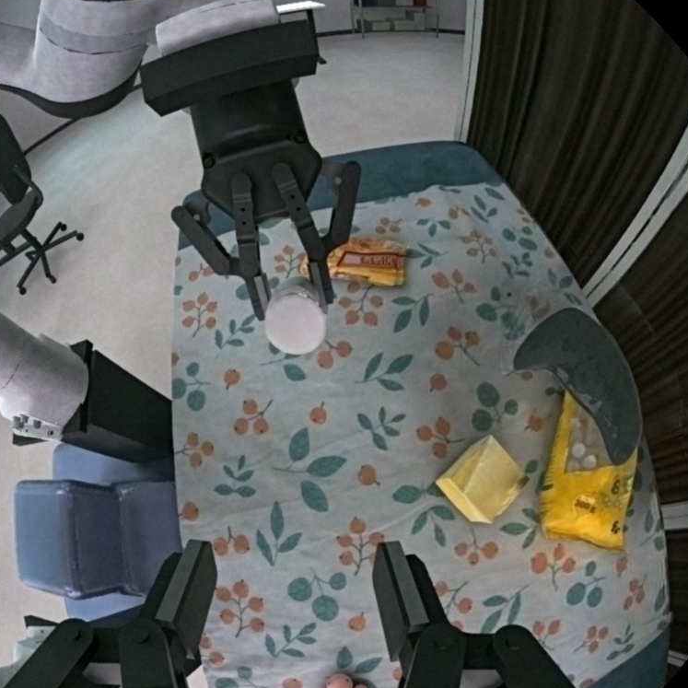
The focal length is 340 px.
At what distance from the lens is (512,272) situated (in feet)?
1.68

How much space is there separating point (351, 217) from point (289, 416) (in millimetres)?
283

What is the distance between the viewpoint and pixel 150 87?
0.11m

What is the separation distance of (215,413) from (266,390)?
7.8 centimetres

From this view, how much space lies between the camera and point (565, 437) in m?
0.36

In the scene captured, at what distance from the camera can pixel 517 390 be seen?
0.42m

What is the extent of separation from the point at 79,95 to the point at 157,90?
0.13m

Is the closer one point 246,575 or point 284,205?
point 284,205

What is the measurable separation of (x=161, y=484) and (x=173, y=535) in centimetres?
10.2

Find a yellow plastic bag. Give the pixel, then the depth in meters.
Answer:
(584,482), 0.321 meters

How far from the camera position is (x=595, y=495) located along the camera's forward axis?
312 millimetres

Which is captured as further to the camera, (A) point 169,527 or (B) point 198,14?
(A) point 169,527

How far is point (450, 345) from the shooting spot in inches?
17.98

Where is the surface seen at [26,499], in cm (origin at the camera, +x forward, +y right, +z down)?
(33.6, -52.6, 26.1)

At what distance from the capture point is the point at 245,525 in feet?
1.17

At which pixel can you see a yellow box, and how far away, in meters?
(486,489), 0.308 meters

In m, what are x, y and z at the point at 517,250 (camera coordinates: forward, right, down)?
(0.533, 0.311, -0.165)

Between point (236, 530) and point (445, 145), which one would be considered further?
point (445, 145)

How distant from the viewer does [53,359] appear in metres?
0.38
